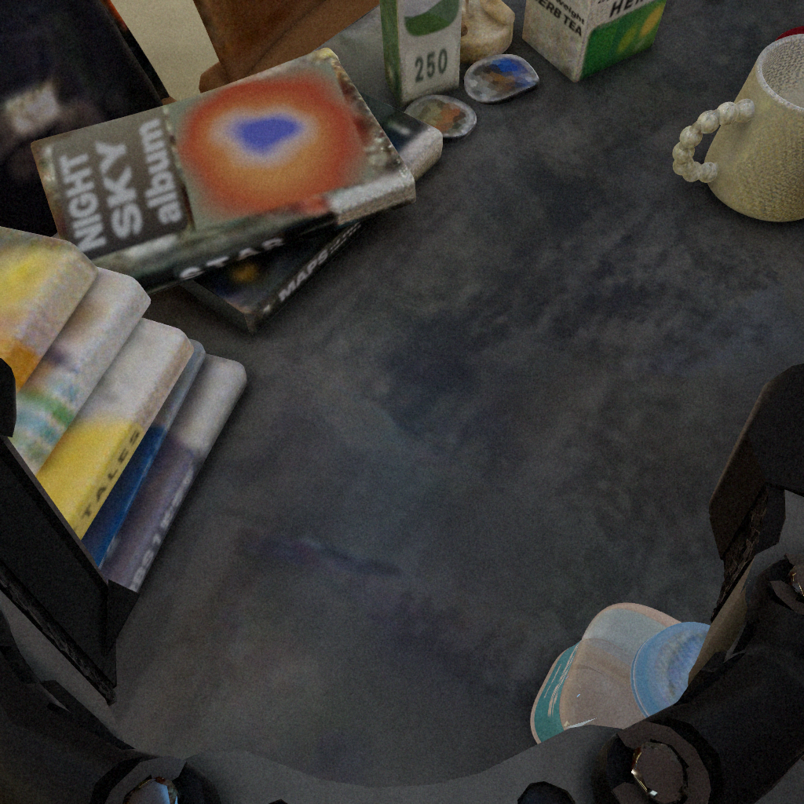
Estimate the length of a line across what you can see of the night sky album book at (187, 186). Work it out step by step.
Actual span ~ 23.2 cm
Endpoints: (57, 229), (380, 125)
Span in pixels = sqrt((380 - 57)**2 + (229 - 125)**2) = 339 px
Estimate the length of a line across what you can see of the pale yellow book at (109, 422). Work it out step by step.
Actual span ~ 3.5 cm
Endpoints: (82, 405), (140, 441)
Span in pixels = sqrt((140 - 82)**2 + (441 - 405)**2) = 68 px
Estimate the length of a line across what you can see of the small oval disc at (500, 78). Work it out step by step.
Actual span ~ 6.3 cm
Endpoints: (466, 92), (531, 66)
Span in pixels = sqrt((531 - 466)**2 + (92 - 66)**2) = 70 px
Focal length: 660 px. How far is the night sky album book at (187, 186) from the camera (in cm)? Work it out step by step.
Depth = focal length * actual span / span in pixels = 660 * 23.2 / 339 = 45.2 cm
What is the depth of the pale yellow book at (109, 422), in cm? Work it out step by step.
Depth = focal length * actual span / span in pixels = 660 * 3.5 / 68 = 34.0 cm
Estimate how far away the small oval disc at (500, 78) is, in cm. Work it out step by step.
Depth = focal length * actual span / span in pixels = 660 * 6.3 / 70 = 59.4 cm
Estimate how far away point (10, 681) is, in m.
0.07
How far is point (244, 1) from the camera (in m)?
1.00
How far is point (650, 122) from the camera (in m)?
0.53
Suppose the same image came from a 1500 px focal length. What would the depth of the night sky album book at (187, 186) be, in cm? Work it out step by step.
Depth = focal length * actual span / span in pixels = 1500 * 23.2 / 339 = 102.7 cm
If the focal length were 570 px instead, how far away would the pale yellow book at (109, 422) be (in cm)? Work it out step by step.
Depth = focal length * actual span / span in pixels = 570 * 3.5 / 68 = 29.3 cm
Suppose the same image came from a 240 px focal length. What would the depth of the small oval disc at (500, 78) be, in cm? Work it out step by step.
Depth = focal length * actual span / span in pixels = 240 * 6.3 / 70 = 21.6 cm
